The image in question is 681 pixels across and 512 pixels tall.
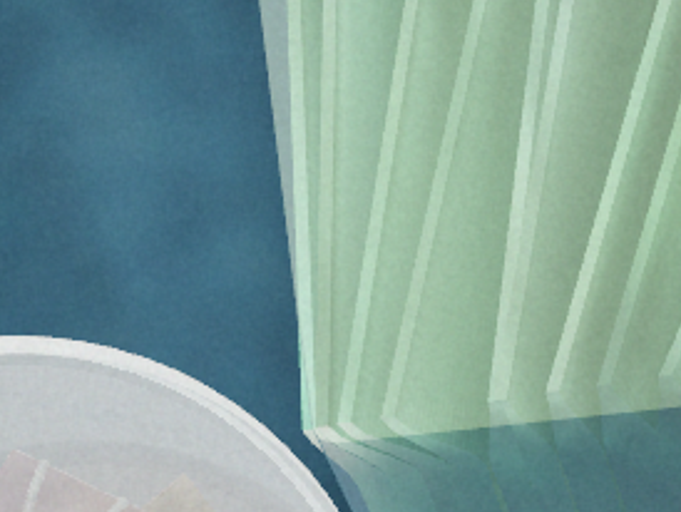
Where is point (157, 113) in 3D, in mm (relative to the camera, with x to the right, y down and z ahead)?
(-27, -21, 543)

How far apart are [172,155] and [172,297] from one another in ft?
0.071

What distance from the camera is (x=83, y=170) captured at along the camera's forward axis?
54.2 centimetres

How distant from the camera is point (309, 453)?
527 mm

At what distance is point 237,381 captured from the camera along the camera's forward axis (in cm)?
53.1

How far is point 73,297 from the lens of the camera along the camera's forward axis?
0.537 m

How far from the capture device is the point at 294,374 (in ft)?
1.740

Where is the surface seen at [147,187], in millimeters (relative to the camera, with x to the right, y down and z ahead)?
(-28, -10, 540)

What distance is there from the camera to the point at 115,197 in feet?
1.773

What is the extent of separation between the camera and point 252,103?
0.542 metres

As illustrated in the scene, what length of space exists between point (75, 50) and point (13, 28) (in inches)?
0.40

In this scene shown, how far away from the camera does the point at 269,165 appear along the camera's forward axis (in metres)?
0.539

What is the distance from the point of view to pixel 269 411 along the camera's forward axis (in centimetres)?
52.9

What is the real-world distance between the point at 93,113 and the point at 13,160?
14 mm

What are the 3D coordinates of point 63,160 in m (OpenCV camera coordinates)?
(-0.041, -0.014, 0.543)
